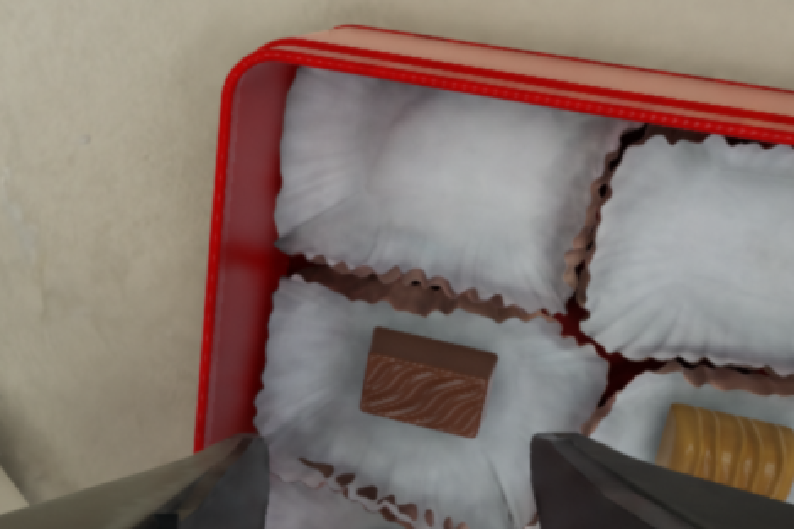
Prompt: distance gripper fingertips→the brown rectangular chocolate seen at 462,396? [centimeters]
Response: 7.7

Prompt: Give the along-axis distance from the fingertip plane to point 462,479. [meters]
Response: 0.097

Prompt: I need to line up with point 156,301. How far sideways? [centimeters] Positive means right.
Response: -7.3

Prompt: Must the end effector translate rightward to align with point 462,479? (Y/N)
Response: Y

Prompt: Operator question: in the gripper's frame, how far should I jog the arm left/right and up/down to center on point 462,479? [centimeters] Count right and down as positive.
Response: 1.8, 1.3

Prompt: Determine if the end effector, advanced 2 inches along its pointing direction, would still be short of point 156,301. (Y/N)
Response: Y

